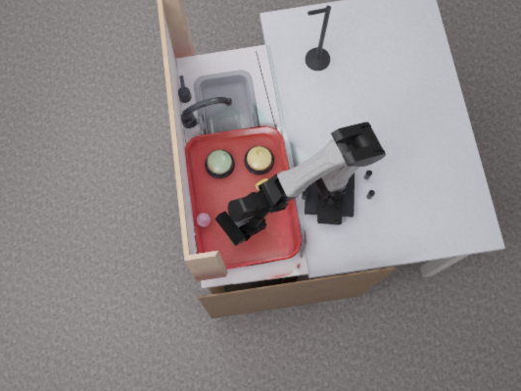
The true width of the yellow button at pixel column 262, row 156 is 0.09 metres.
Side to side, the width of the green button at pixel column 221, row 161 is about 0.09 metres.
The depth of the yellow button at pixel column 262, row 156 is 2.04 metres.
